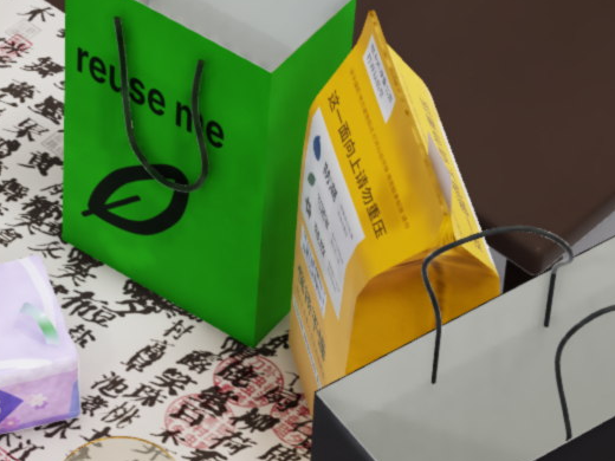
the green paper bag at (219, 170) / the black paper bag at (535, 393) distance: 0.30 meters
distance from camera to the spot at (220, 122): 2.06 meters
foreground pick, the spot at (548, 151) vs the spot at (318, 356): the spot at (318, 356)
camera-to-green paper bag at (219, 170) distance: 2.09 meters
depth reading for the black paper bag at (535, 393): 1.90 meters
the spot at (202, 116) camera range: 2.07 meters
